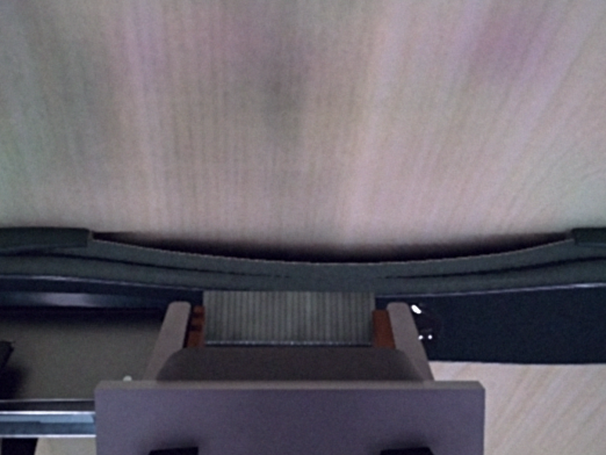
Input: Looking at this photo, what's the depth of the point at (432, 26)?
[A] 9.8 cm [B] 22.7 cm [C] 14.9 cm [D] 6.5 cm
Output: C
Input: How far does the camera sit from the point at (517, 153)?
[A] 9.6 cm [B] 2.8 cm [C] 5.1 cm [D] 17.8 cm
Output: D
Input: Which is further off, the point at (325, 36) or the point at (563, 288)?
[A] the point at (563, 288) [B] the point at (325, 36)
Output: A
